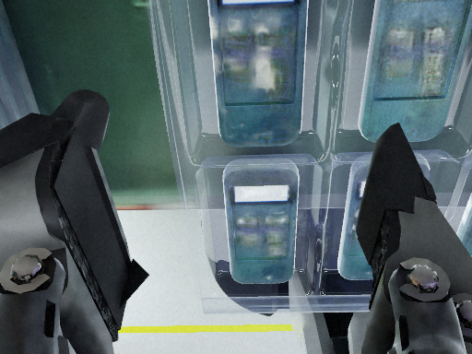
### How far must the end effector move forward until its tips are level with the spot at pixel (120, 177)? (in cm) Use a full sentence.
Ignoring sideways offset, the spot at pixel (120, 177) is ahead of the fingertips along the gripper's axis by 14.4 cm.

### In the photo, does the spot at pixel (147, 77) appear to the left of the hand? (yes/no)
yes

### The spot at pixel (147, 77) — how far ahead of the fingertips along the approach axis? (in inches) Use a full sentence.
Measured along the approach axis, the fingertips are short of the spot at pixel (147, 77) by 6.0 in.

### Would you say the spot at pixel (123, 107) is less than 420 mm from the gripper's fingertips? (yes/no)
yes

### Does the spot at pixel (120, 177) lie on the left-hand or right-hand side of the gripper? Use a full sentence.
Relative to the gripper, the spot at pixel (120, 177) is on the left.

